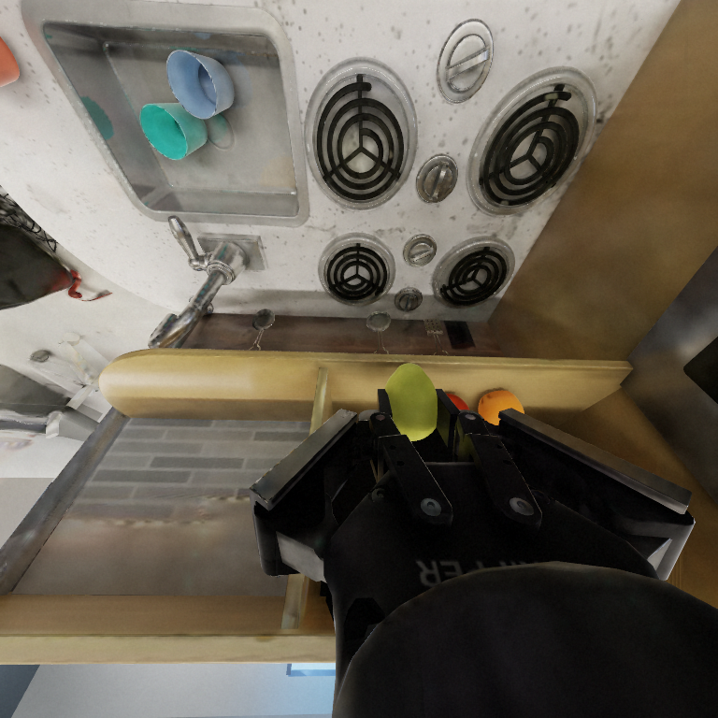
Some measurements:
- For this image, determine the depth of the faucet at pixel (190, 315).
- I'd estimate 28.0 cm.
- Identify the one closer to the camera: the stove knob at pixel (466, 68) or the teal cup at pixel (162, 129).
- Closer: the stove knob
- distance from camera to the blue cup at pixel (206, 81)?
- Roughly 29.1 cm from the viewpoint.
